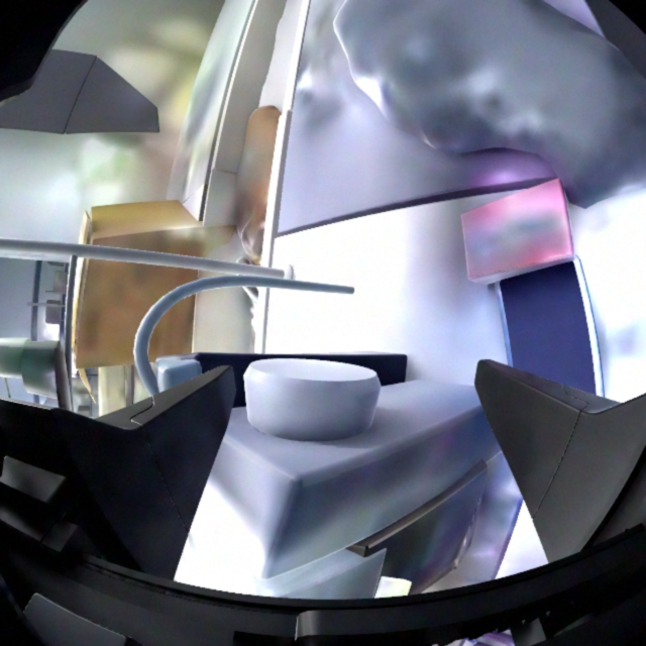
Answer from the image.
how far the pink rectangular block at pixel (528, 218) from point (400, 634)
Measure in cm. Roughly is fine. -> About 25 cm apart.
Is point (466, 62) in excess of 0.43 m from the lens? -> no
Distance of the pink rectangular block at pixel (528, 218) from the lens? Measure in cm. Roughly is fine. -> The pink rectangular block at pixel (528, 218) sits about 20 cm away.
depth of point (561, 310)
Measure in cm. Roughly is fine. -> I'd estimate 20 cm.
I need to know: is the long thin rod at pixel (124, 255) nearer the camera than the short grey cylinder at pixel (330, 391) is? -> no
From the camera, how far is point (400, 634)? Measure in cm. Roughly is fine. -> 2 cm or so.
